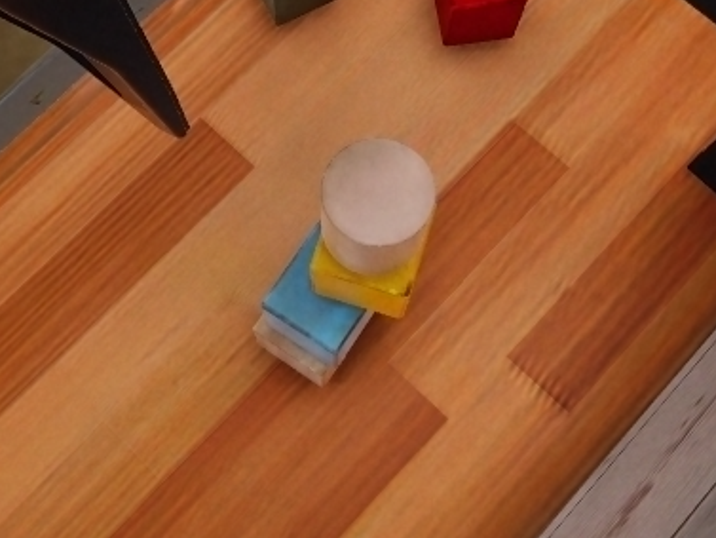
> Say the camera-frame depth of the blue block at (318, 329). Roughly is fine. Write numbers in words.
twenty-eight centimetres
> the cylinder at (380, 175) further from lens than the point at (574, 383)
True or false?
false
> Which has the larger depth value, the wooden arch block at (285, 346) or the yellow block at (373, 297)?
the wooden arch block
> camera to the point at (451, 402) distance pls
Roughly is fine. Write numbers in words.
thirty-three centimetres
